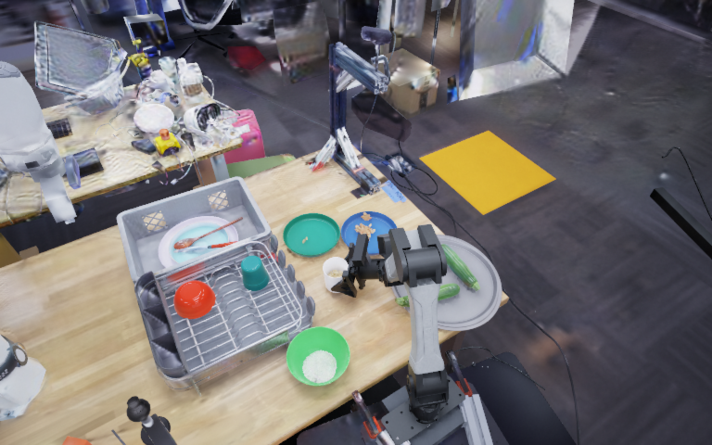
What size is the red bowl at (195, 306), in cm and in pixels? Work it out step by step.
Actual size ≈ 10.0 cm
Edges: (194, 281), (194, 318)
Size in the image = 318 - 281 = 37 px
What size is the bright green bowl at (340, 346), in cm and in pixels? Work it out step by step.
Actual size ≈ 15.7 cm
Edges: (289, 370), (346, 342)
Size in the image = sqrt((346 - 289)^2 + (370 - 342)^2) = 64 px
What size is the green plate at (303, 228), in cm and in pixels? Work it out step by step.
Actual size ≈ 18.6 cm
Edges: (282, 235), (340, 235)
Size in the image = 340 - 282 = 58 px
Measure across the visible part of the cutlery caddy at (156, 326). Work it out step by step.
Actual size ≈ 6.8 cm
Edges: (145, 330), (173, 321)
Size in the image = sqrt((173 - 145)^2 + (330 - 321)^2) = 29 px
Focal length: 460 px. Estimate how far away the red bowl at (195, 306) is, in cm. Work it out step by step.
Distance = focal length * actual size / size in the image = 460 * 10.0 / 37 = 124.3 cm
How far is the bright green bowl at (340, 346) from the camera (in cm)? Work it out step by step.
Distance = focal length * actual size / size in the image = 460 * 15.7 / 64 = 112.8 cm
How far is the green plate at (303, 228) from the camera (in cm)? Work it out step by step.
Distance = focal length * actual size / size in the image = 460 * 18.6 / 58 = 147.5 cm
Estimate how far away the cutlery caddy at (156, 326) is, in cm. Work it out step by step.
Distance = focal length * actual size / size in the image = 460 * 6.8 / 29 = 107.9 cm
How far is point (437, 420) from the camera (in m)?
1.04
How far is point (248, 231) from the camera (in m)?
1.51
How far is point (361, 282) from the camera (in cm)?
125.3
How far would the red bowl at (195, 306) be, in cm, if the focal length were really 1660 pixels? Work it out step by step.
Distance = focal length * actual size / size in the image = 1660 * 10.0 / 37 = 448.6 cm
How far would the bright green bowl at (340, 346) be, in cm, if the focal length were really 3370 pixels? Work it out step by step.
Distance = focal length * actual size / size in the image = 3370 * 15.7 / 64 = 826.7 cm
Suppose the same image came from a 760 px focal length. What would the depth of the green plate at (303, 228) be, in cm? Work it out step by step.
Distance = focal length * actual size / size in the image = 760 * 18.6 / 58 = 243.7 cm
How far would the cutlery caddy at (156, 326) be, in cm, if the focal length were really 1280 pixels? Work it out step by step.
Distance = focal length * actual size / size in the image = 1280 * 6.8 / 29 = 300.1 cm
